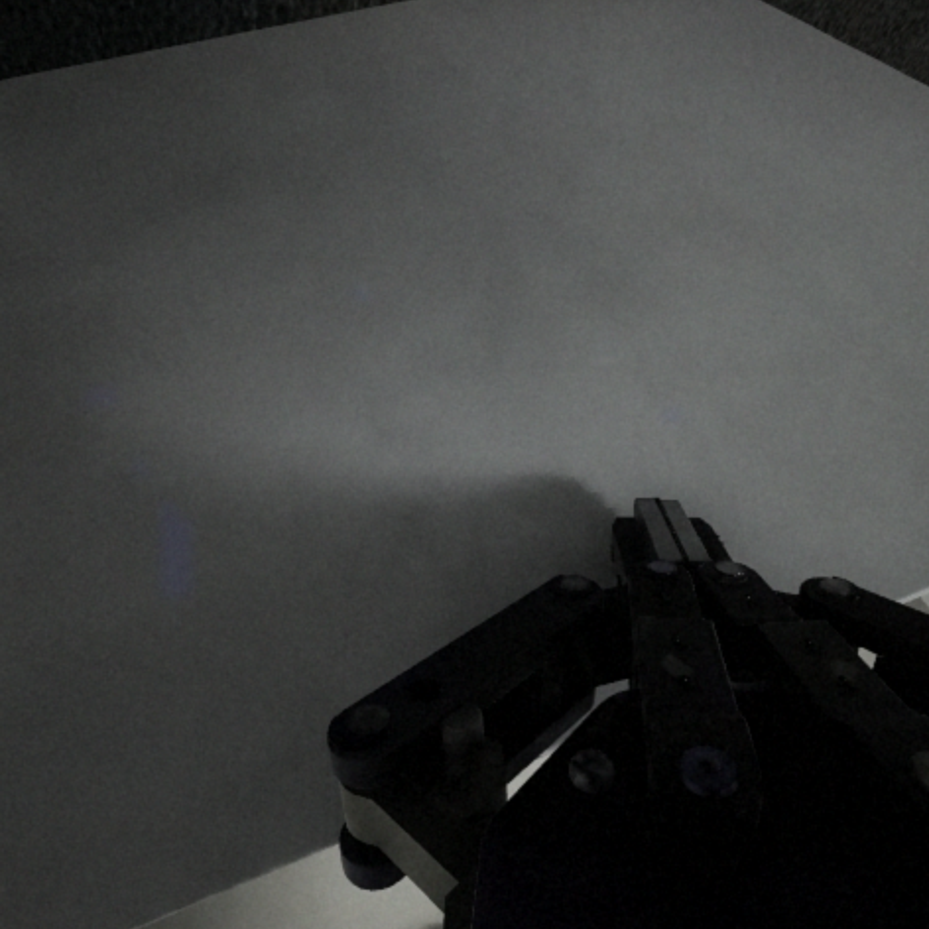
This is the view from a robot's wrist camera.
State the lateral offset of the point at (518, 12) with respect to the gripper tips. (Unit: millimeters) Should be 49mm to the left.
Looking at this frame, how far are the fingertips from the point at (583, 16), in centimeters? approx 40.9cm
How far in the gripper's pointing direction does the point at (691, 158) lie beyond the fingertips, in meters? 0.187m forward.
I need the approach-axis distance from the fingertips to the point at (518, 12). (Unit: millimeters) I'd say 362mm.
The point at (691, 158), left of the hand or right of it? Right.
